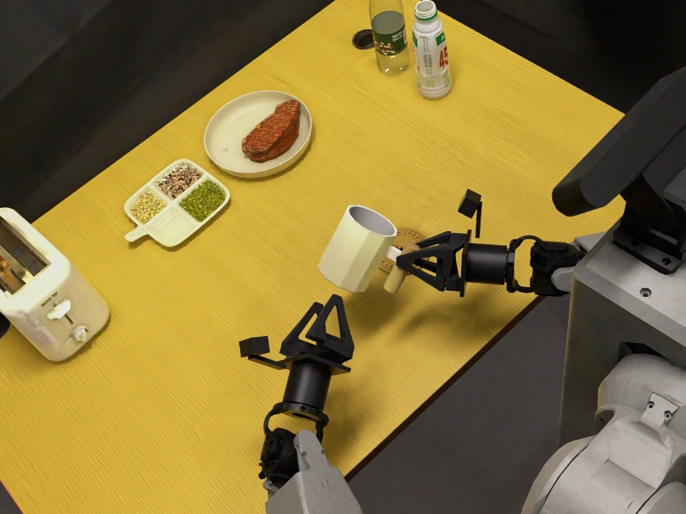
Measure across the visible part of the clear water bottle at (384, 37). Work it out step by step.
Real size ≈ 6.2 cm
Edge pixels: (373, 39), (406, 35)
Size in the image = √((406 - 373)² + (39 - 35)²) = 33 px
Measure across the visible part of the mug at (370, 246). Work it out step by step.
Real size ≈ 12.7 cm
Edge pixels: (340, 288), (389, 220)
Size in the image = √((389 - 340)² + (288 - 220)²) = 84 px
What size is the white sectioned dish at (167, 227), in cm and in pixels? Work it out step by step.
Real size ≈ 19.7 cm
Edge pixels: (129, 241), (211, 174)
Size in the image = √((211 - 129)² + (241 - 174)²) = 106 px
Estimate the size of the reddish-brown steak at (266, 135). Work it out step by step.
Real size ≈ 14.4 cm
Edge pixels: (247, 154), (299, 103)
Size in the image = √((299 - 247)² + (154 - 103)²) = 73 px
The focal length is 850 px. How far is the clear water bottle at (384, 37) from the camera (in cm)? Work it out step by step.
Distance = focal length × real size / size in the image = 850 × 6.2 / 33 = 159.7 cm
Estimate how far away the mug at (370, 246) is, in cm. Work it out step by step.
Distance = focal length × real size / size in the image = 850 × 12.7 / 84 = 128.5 cm
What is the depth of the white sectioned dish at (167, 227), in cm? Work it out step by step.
Distance = focal length × real size / size in the image = 850 × 19.7 / 106 = 158.0 cm
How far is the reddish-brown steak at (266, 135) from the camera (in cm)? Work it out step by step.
Distance = focal length × real size / size in the image = 850 × 14.4 / 73 = 167.7 cm
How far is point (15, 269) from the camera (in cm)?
135.4
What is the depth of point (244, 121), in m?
1.68
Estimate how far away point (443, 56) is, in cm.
155.4
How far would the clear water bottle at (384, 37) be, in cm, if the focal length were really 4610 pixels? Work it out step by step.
Distance = focal length × real size / size in the image = 4610 × 6.2 / 33 = 866.1 cm
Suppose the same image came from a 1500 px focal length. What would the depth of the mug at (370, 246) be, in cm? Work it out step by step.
Distance = focal length × real size / size in the image = 1500 × 12.7 / 84 = 226.8 cm
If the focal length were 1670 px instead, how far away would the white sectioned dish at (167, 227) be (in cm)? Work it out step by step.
Distance = focal length × real size / size in the image = 1670 × 19.7 / 106 = 310.4 cm
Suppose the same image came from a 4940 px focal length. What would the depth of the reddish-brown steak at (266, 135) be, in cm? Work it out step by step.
Distance = focal length × real size / size in the image = 4940 × 14.4 / 73 = 974.5 cm
